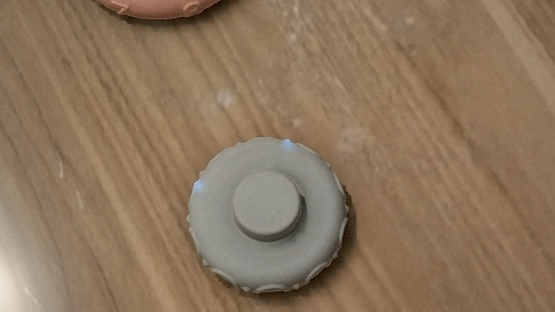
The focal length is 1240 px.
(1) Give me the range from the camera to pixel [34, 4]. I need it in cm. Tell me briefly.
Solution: Close to 52.1 cm.
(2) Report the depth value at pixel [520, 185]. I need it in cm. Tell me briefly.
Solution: Close to 49.2 cm.
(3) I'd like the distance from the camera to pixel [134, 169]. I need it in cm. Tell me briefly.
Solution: Somewhere near 49.7 cm.
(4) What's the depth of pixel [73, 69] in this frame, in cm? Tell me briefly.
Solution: 51.1 cm from the camera.
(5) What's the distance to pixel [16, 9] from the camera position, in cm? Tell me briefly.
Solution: 52.0 cm from the camera.
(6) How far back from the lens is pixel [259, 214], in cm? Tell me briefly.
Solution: Estimated at 46.3 cm.
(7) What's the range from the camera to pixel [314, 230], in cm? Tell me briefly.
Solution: Maybe 47.0 cm.
